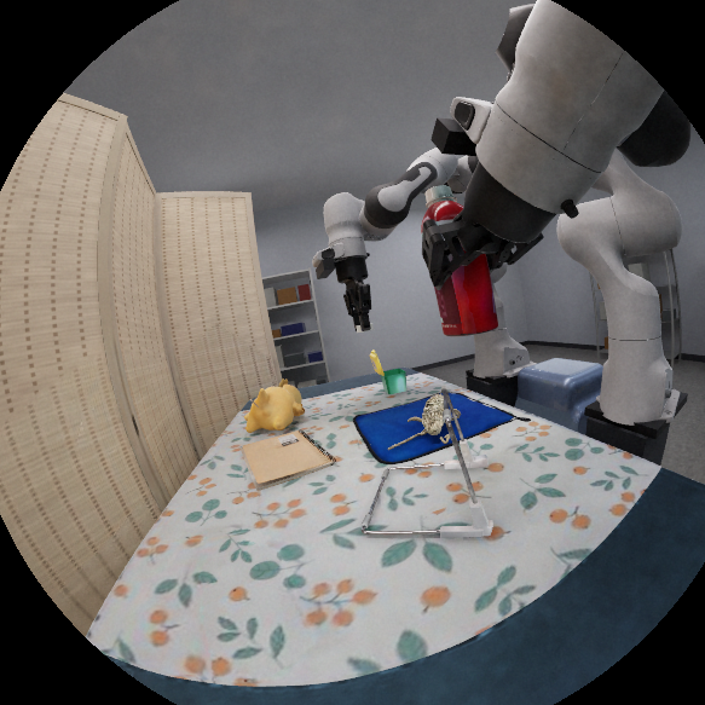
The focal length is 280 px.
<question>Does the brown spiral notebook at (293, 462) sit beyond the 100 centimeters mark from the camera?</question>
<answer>no</answer>
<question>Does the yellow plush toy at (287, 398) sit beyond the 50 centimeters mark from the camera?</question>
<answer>yes</answer>
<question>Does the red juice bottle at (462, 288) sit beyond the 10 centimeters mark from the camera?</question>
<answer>yes</answer>
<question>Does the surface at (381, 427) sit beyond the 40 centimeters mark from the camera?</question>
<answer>yes</answer>
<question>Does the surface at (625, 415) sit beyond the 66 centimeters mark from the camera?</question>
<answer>no</answer>
